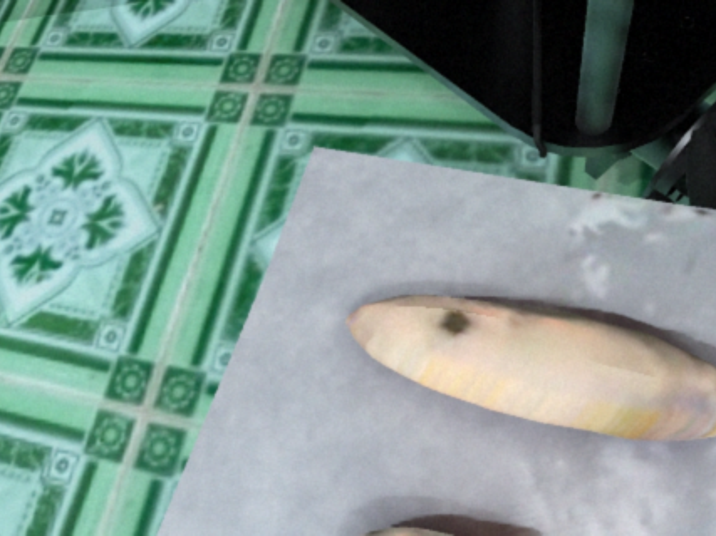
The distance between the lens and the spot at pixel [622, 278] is 21.1cm.
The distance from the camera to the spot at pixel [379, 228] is 23.6cm.
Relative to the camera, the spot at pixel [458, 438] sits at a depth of 20.2cm.
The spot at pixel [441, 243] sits 22.9cm from the camera.
